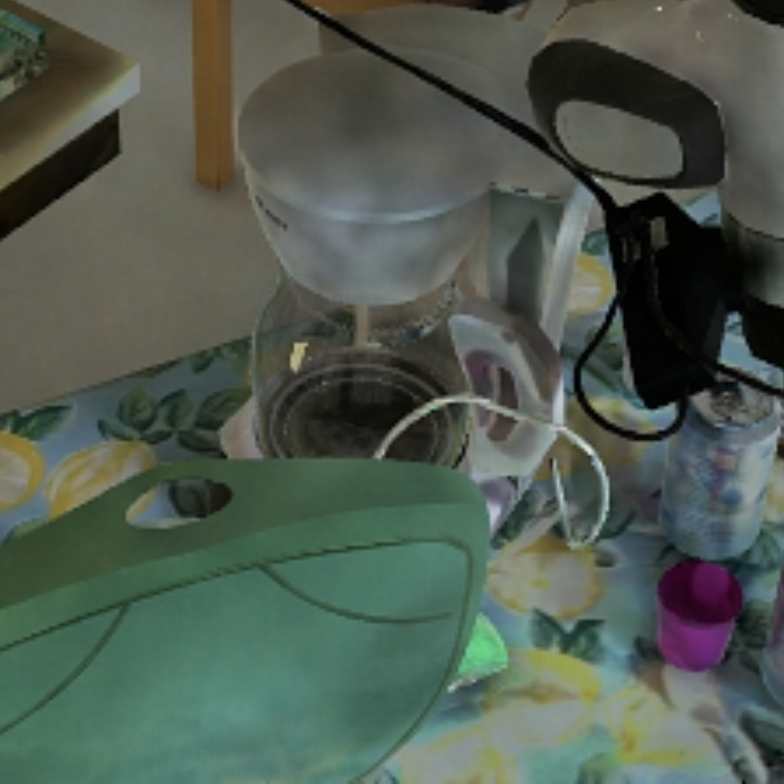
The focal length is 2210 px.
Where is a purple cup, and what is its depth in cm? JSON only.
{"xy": [691, 621], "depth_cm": 139.3}
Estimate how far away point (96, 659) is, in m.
0.884
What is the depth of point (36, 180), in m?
1.719
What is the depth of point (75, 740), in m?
0.904
